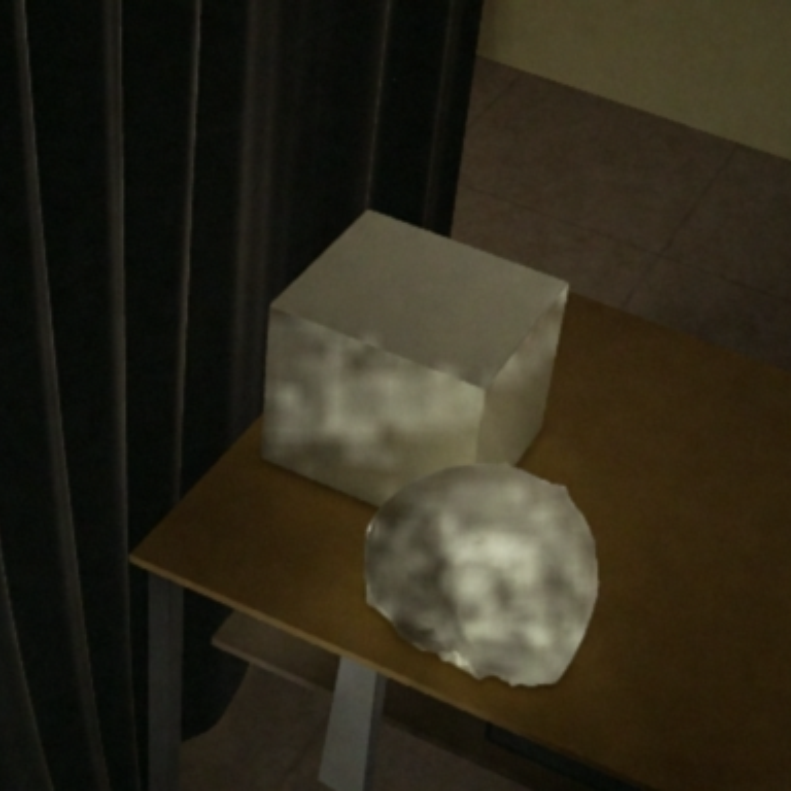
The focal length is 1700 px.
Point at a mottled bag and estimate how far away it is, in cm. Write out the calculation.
Location: (532, 583)
Edge pixels: (377, 511), (591, 617)
Size in pixels = √((591 - 377)² + (617 - 511)²) = 239 px
Actual size ≈ 25.5 cm
Depth = focal length × actual size / size in pixels = 1700 × 25.5 / 239 = 181.4 cm
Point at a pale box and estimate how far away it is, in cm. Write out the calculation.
Location: (351, 373)
Edge pixels: (357, 498), (452, 239)
Size in pixels = √((452 - 357)² + (498 - 239)²) = 276 px
Actual size ≈ 32.9 cm
Depth = focal length × actual size / size in pixels = 1700 × 32.9 / 276 = 202.6 cm
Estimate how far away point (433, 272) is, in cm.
199.0
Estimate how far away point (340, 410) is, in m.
1.944
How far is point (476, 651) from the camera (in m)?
1.800
